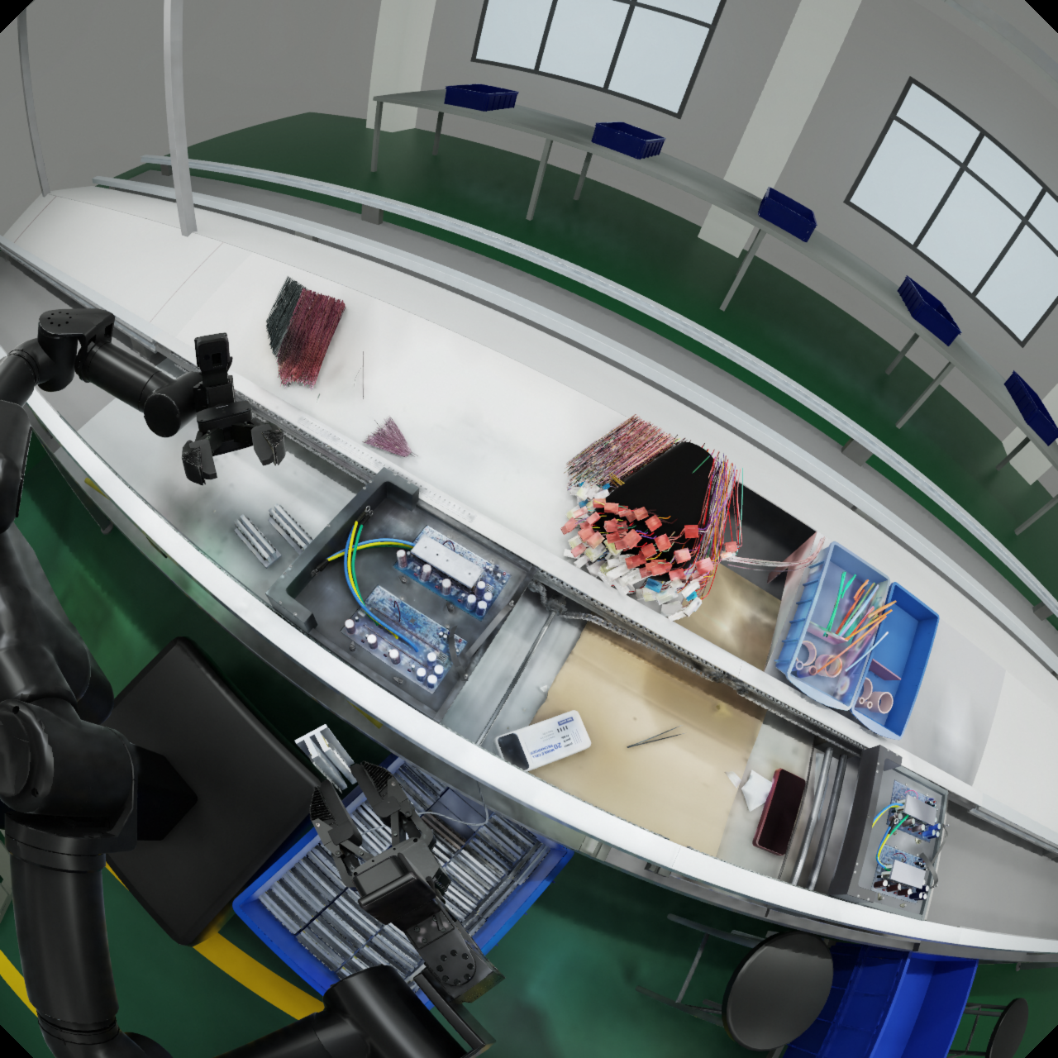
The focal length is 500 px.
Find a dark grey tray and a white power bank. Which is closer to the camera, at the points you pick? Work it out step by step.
Dark grey tray: pixel (395, 512), depth ~ 81.7 cm
White power bank: pixel (540, 741), depth ~ 73.5 cm
Comparison: 73.5 < 81.7
Answer: white power bank
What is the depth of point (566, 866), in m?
1.18
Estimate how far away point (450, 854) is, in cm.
92.3
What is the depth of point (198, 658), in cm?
102.5
